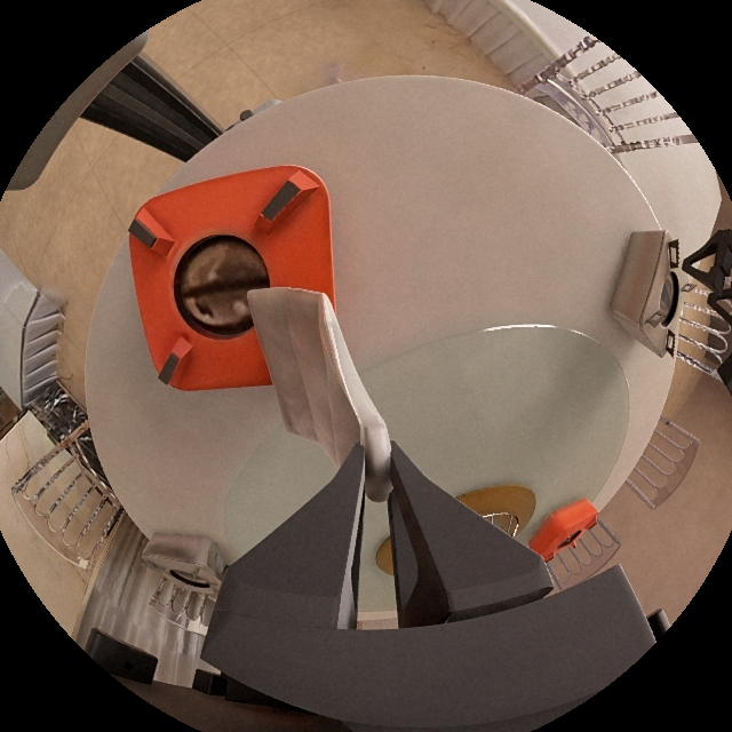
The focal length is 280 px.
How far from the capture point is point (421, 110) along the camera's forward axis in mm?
192

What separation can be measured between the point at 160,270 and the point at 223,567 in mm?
565

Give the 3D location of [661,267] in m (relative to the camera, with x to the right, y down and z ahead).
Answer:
(0.424, -0.142, 0.212)

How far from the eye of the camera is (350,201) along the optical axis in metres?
0.23

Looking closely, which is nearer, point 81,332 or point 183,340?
point 183,340

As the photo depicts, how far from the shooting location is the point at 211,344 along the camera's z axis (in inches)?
7.74

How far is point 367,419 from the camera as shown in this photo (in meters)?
0.10

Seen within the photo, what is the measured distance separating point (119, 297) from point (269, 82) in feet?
3.47

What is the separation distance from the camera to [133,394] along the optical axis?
0.28 metres

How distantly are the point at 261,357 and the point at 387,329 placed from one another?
136 millimetres

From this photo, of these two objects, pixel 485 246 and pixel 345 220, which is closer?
pixel 345 220

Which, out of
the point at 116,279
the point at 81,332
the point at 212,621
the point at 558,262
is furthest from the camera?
the point at 81,332

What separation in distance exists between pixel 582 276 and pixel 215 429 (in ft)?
1.76

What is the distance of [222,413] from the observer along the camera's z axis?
0.30m

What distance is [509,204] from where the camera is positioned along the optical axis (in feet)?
0.80

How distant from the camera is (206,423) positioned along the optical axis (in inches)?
12.15

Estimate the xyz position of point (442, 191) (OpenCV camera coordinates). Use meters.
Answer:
(0.077, -0.176, 0.234)
